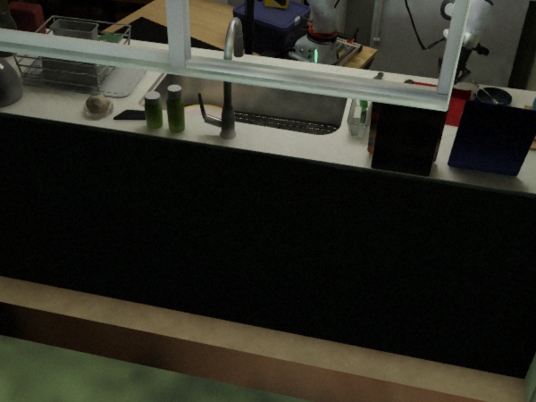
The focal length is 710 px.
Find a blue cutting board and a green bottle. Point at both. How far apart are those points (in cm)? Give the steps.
Blue cutting board: pixel (480, 133), depth ≈ 223.3 cm
Green bottle: pixel (175, 98), depth ≈ 243.5 cm
Gap across the image ≈ 98.3 cm
Depth gap = 243.5 - 223.3 = 20.2 cm
Distance = √(gap across the image² + depth gap²) = √(98.3² + 20.2²) = 100.4 cm
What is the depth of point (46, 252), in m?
3.056
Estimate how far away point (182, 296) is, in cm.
302.0
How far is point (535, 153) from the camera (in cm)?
245.3
